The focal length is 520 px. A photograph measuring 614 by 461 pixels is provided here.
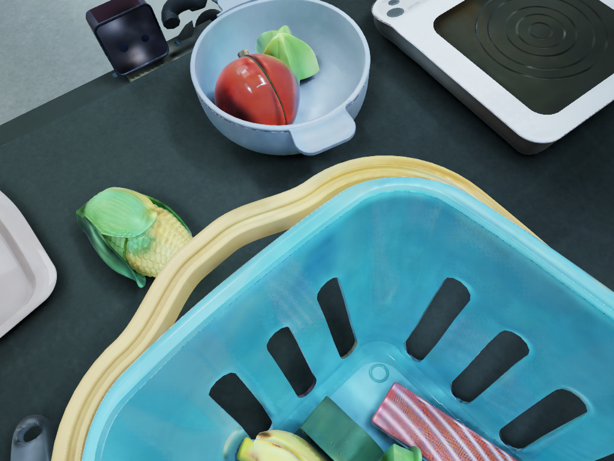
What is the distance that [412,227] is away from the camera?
0.222m

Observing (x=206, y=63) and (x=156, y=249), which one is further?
(x=206, y=63)

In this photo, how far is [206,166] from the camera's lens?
369mm

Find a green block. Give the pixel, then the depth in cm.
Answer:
(333, 434), 25.3 cm

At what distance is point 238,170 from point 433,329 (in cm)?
17.0

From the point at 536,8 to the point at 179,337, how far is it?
35.0cm

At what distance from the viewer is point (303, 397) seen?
28.4 centimetres

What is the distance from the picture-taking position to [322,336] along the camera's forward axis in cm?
26.0

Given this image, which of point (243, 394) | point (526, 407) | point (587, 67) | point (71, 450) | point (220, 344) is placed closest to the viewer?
point (71, 450)

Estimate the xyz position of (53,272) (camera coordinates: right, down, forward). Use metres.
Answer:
(-0.159, 0.027, 0.324)

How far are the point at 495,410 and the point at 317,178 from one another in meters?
0.153

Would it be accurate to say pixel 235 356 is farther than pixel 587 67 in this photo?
No

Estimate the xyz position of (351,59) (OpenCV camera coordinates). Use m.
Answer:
(0.032, -0.123, 0.373)

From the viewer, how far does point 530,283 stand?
19.5 centimetres

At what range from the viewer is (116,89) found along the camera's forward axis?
0.405m

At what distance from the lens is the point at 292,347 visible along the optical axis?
30.7cm

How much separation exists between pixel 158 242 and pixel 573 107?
10.82 inches

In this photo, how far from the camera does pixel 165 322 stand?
193 mm
